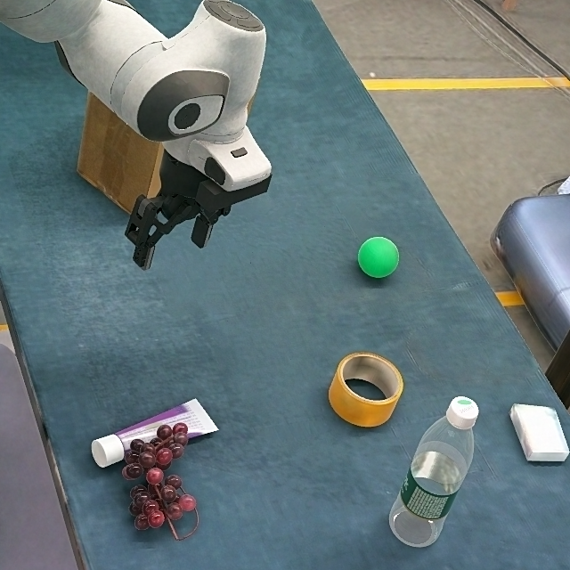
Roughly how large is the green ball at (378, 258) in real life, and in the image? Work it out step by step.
Actual size ≈ 5.9 cm
Edges: (378, 236), (378, 277)
Apparent size = 277 − 236 = 41 px
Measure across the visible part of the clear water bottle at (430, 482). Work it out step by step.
Actual size ≈ 6.2 cm
Edges: (407, 472), (456, 493)
Apparent size = √((456 − 407)² + (493 − 472)²) = 53 px
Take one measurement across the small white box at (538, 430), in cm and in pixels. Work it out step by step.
Actual size ≈ 8.2 cm
Edges: (530, 405), (549, 461)
Apparent size = √((549 − 530)² + (461 − 405)²) = 59 px
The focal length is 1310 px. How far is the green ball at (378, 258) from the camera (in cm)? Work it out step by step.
Depth = focal length × actual size ÷ apparent size = 1310 × 5.9 ÷ 41 = 188.5 cm
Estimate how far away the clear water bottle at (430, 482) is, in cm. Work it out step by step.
Depth = focal length × actual size ÷ apparent size = 1310 × 6.2 ÷ 53 = 153.2 cm
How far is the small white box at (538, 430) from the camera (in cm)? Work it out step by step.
Depth = focal length × actual size ÷ apparent size = 1310 × 8.2 ÷ 59 = 182.1 cm
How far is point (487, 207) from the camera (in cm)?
331.9
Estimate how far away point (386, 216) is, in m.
2.016
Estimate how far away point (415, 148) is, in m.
3.424
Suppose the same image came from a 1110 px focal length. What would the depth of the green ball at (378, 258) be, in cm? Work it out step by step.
Depth = focal length × actual size ÷ apparent size = 1110 × 5.9 ÷ 41 = 159.7 cm
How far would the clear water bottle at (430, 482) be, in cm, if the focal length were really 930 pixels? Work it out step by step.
Depth = focal length × actual size ÷ apparent size = 930 × 6.2 ÷ 53 = 108.8 cm
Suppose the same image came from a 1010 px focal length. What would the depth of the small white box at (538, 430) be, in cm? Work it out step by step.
Depth = focal length × actual size ÷ apparent size = 1010 × 8.2 ÷ 59 = 140.4 cm
